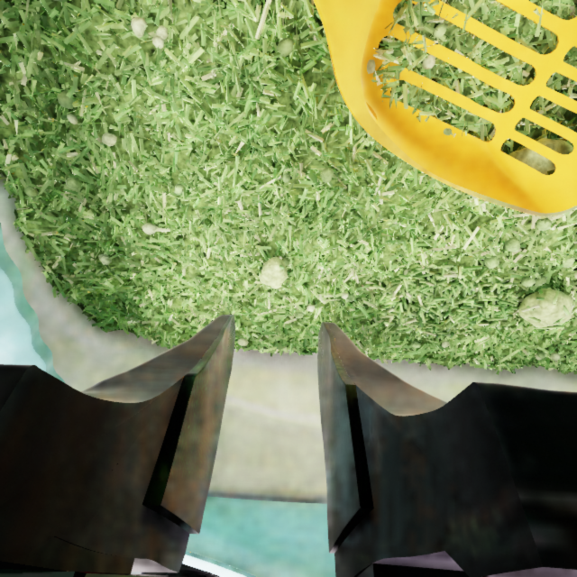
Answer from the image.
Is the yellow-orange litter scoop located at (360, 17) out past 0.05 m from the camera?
Yes
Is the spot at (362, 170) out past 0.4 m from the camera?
No
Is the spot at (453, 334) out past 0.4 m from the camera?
No
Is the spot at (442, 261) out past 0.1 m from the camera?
Yes
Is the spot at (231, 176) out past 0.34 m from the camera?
No
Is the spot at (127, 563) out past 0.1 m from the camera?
No
